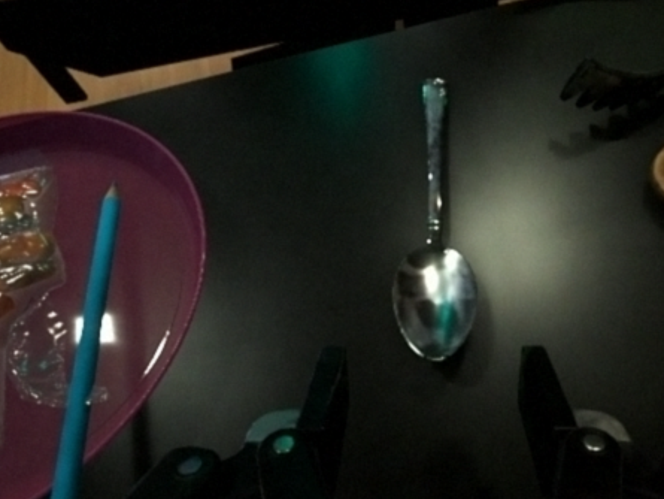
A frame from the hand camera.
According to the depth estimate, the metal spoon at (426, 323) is 8.3 inches from the camera.
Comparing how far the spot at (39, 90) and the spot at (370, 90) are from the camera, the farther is the spot at (39, 90).
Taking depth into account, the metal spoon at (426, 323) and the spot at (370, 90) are 5.5 inches apart.
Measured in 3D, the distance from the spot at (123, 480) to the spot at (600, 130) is 10.3 inches.
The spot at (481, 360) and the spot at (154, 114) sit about 8.5 inches from each other.
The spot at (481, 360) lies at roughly 8.1 inches from the camera.
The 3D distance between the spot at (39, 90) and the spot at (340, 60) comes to 54.1 inches.
